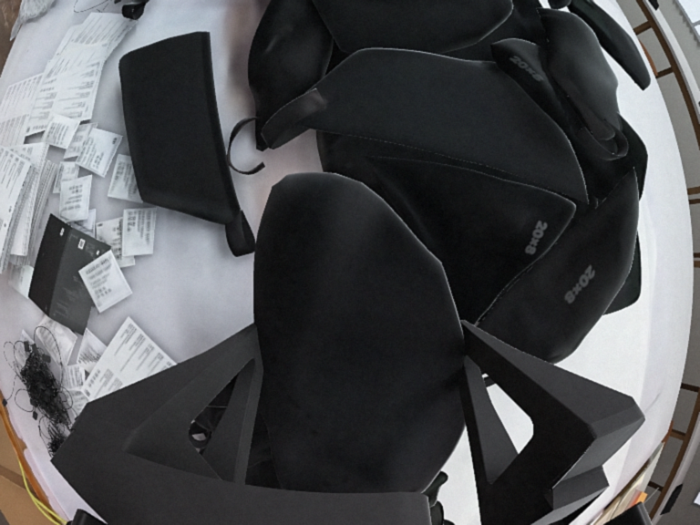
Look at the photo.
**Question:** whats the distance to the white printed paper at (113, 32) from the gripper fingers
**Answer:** 0.390 m

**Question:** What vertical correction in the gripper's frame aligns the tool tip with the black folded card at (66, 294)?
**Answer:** 0.030 m down

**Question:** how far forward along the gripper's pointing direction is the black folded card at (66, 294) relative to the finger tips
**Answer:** 0.056 m

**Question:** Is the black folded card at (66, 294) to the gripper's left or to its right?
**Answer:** left

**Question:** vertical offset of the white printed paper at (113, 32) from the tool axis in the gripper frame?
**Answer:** 0.217 m up

